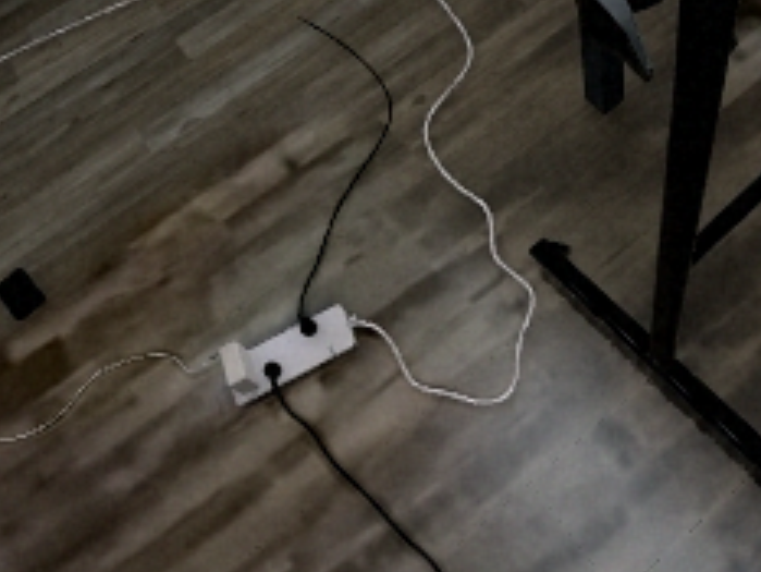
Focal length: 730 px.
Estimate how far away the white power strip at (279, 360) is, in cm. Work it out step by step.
Actual span: about 22.7 cm
Edge pixels: (225, 381), (352, 333)
Apparent span = sqrt((352 - 225)^2 + (381 - 333)^2) = 136 px
Depth = focal length * actual span / apparent span = 730 * 22.7 / 136 = 121.8 cm
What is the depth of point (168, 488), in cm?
125.3
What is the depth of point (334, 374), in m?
1.30
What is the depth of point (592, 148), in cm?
144.5
